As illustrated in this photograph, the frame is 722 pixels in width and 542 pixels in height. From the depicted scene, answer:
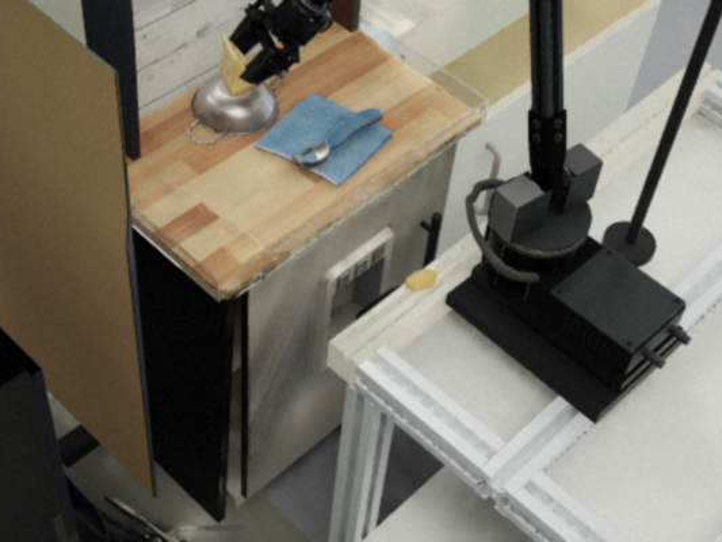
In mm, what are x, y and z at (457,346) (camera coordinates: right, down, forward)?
(96, 75, 1200)

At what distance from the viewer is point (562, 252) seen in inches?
43.20

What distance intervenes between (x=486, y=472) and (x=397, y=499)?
0.56 m

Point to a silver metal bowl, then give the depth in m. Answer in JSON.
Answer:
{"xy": [220, 114], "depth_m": 1.287}

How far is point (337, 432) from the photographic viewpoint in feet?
5.46

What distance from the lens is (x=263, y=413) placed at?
1434mm

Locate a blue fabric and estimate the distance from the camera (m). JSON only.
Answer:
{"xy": [321, 119], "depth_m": 1.310}

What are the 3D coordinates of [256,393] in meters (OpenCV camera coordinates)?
(-0.120, 0.141, 1.387)

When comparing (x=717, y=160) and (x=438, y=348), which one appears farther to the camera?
(x=717, y=160)

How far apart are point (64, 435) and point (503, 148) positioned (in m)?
0.69

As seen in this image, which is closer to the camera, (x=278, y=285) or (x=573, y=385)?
(x=573, y=385)

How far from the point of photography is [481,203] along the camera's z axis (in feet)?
5.25

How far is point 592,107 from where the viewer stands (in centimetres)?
168.9

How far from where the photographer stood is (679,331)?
1.09 metres

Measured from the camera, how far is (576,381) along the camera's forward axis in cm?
111.3

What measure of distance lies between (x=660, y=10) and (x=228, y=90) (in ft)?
4.40

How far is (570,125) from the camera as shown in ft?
5.47

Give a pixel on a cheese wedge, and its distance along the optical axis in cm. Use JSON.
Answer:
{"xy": [230, 58], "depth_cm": 123.4}

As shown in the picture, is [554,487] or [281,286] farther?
[281,286]

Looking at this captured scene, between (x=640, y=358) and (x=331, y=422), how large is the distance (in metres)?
0.61

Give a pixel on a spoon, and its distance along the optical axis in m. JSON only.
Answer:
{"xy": [323, 152], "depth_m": 1.274}
